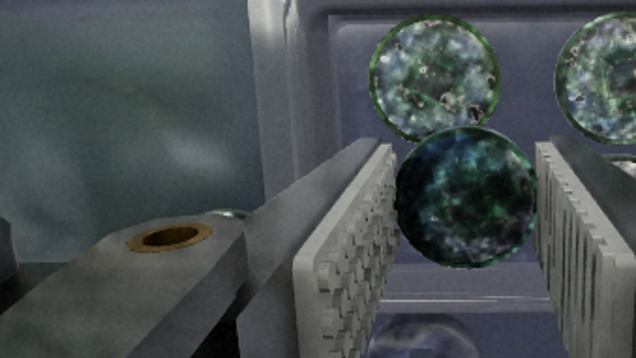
**Question:** What's farther from the viewpoint: the spot at pixel (23, 104) or the spot at pixel (464, 77)?
**Answer:** the spot at pixel (23, 104)

**Question:** What's farther from the viewpoint: the spot at pixel (496, 255) or the spot at pixel (62, 15)?
**Answer:** the spot at pixel (62, 15)

**Question:** What's farther from the viewpoint: the spot at pixel (122, 17) or the spot at pixel (575, 75)?
**Answer:** the spot at pixel (122, 17)

